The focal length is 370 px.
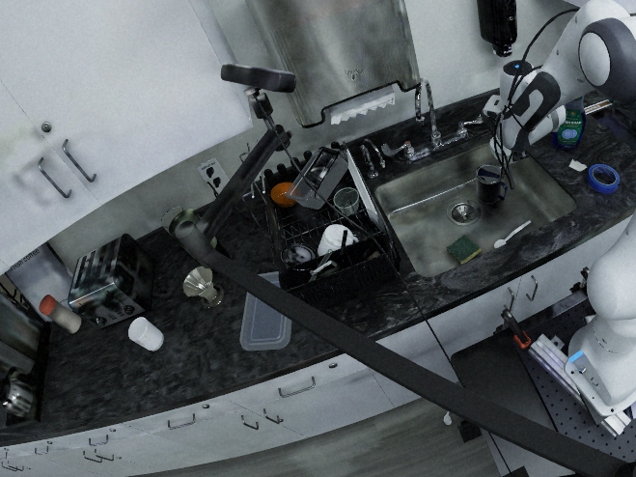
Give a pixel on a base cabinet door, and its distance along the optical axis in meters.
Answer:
(150, 447), 1.194 meters

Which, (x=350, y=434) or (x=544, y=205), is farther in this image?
(x=350, y=434)

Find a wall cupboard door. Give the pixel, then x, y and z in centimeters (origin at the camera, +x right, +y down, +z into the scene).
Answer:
[131, 83], at (-34.8, -28.6, 58.7)

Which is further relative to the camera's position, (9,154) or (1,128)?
(9,154)

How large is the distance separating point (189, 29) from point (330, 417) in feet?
4.309

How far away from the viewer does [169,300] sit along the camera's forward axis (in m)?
1.146

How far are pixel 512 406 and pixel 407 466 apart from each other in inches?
34.01

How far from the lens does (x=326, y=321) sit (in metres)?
0.367

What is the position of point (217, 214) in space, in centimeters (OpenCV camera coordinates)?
(-13.8, -3.3, 49.6)

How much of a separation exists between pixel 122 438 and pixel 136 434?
0.085 meters

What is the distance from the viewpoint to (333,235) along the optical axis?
2.850 feet

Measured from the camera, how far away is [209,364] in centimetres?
94.4

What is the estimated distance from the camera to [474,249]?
1.050 meters

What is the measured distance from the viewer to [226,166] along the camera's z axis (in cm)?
114.3

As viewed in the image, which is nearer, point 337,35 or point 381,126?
point 337,35

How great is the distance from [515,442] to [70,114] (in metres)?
0.838

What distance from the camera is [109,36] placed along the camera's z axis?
20.14 inches

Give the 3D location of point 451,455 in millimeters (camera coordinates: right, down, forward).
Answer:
(552, 914, 1300)

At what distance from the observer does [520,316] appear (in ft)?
3.530
